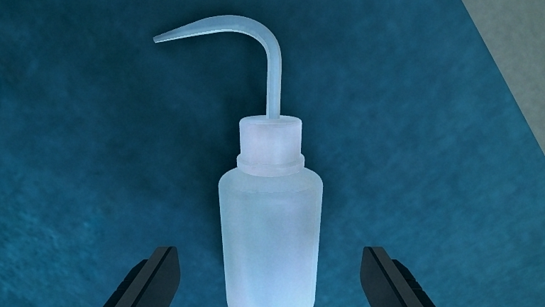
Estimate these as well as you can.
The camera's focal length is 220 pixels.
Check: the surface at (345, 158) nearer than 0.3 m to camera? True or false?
true

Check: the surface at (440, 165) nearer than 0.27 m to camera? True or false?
true

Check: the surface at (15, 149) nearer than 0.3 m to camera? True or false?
true

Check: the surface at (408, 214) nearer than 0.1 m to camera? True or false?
false

